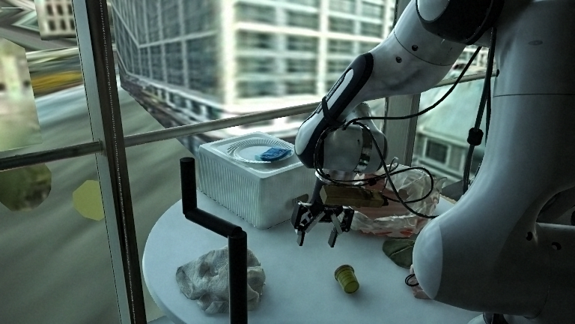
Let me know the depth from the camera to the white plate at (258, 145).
1555 mm

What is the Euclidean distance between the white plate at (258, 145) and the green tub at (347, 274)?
623 mm

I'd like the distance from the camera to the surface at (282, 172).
1343 mm

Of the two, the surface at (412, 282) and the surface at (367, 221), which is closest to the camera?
The surface at (412, 282)

